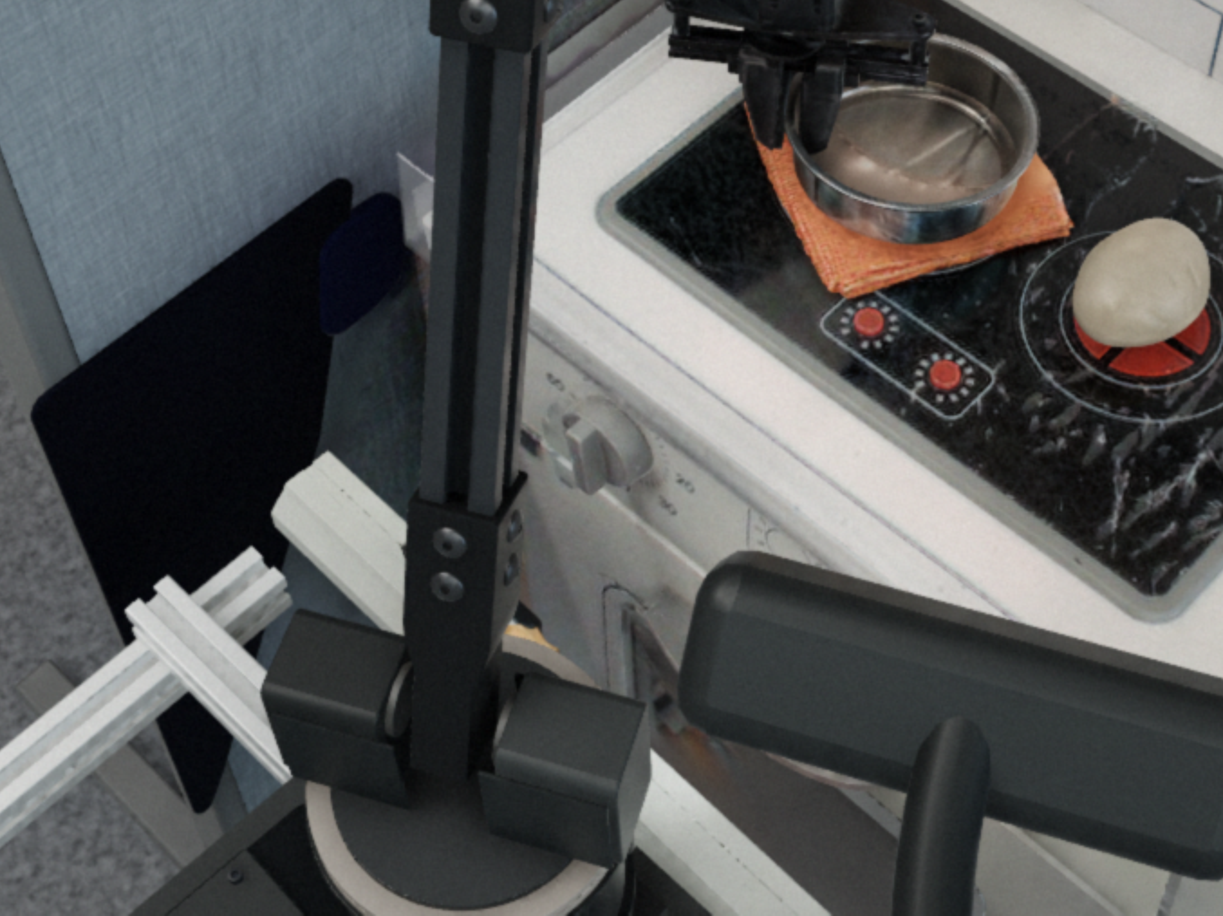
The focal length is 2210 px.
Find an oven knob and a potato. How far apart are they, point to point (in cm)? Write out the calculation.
Oven knob: at (615, 458), depth: about 88.4 cm
Potato: at (1135, 282), depth: about 80.9 cm
Gap in the image plane: about 20.2 cm
Depth gap = 88.4 - 80.9 = 7.5 cm
Total distance = sqrt(gap in the image plane^2 + depth gap^2) = sqrt(20.2^2 + 7.5^2) = 21.5 cm
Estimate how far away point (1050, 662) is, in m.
0.335
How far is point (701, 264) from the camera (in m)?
0.873
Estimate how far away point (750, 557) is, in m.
0.356
